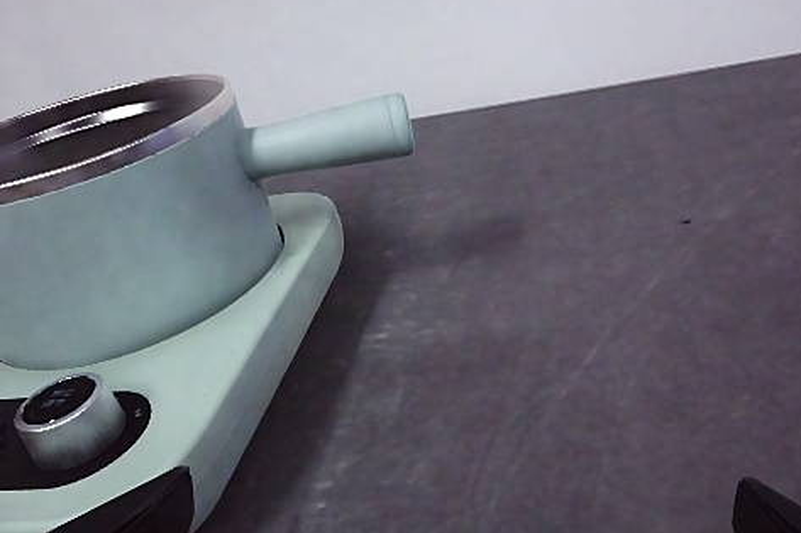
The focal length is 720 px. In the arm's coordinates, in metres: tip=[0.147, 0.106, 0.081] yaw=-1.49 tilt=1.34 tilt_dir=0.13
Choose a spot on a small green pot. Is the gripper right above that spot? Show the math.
Small green pot: at (183, 210)
Spot straight below the gripper: below the image
Offset right in the image ≈ -0.125 m
Offset up in the image ≈ 0.196 m
Image right, in the arm's axes = (cos(yaw), sin(yaw)) = (cos(-1.49), sin(-1.49)) = (0.081, -0.997)
Image up, in the arm's axes = (-sin(yaw), cos(yaw)) = (0.997, 0.081)
Move = offset right · image right + offset up · image up = -0.125 · (0.081, -0.997) + 0.196 · (0.997, 0.081) = (0.185, 0.141) m
Target = tip + move = (0.147, 0.106) + (0.185, 0.141) = (0.332, 0.247) m
Distance to move = √(0.185² + 0.141²) = 0.233 m
Lined up (within 0.02 m)? 0.233 ≥ 0.02, so no
